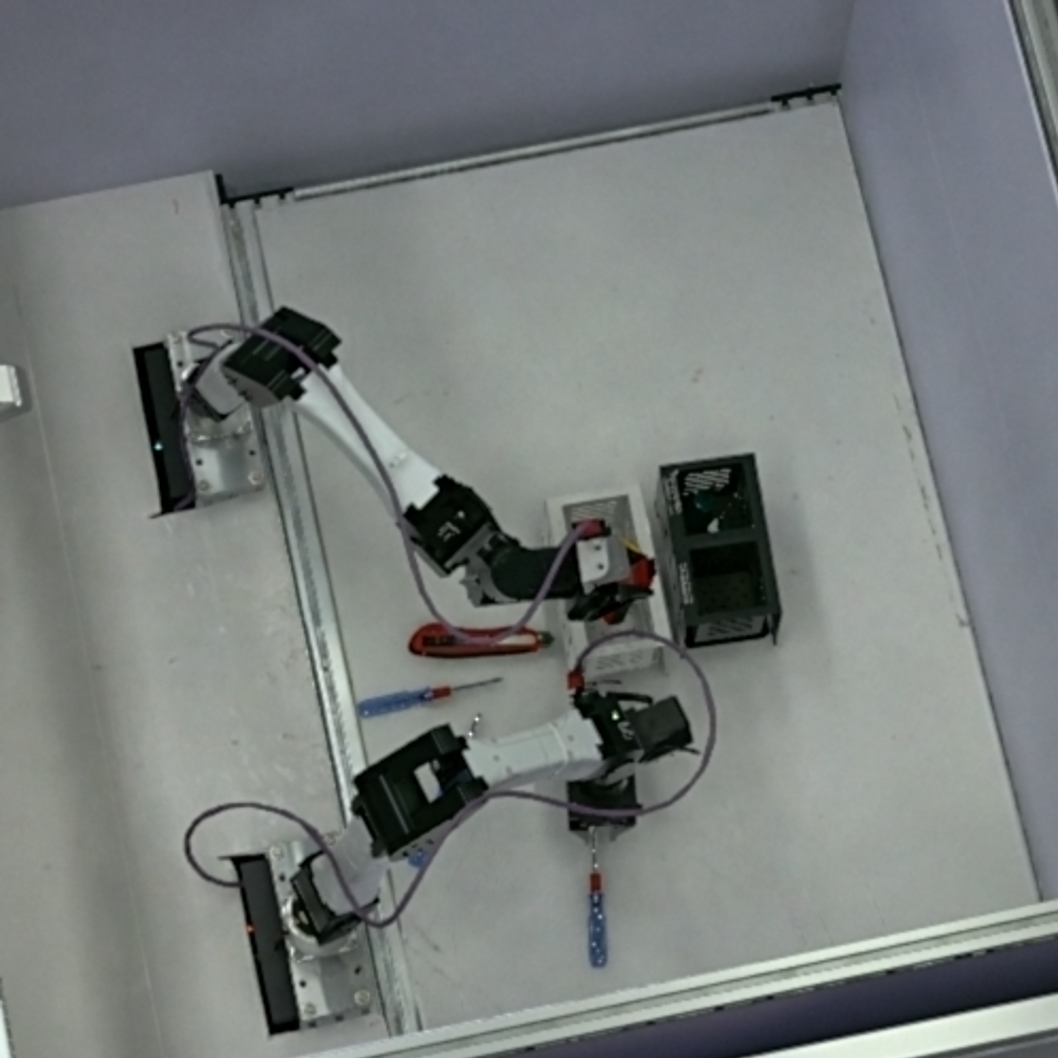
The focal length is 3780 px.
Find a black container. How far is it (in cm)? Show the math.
Pixel: (702, 561)
Edges: (701, 458), (733, 643)
Size in pixels = sqrt((733 - 701)^2 + (643 - 458)^2) = 188 px
Actual size: about 22.4 cm
Depth = focal length * actual size / size in pixels = 3780 * 22.4 / 188 = 450.4 cm
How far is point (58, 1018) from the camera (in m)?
4.147
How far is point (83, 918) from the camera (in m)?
4.178
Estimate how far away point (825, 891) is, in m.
4.227
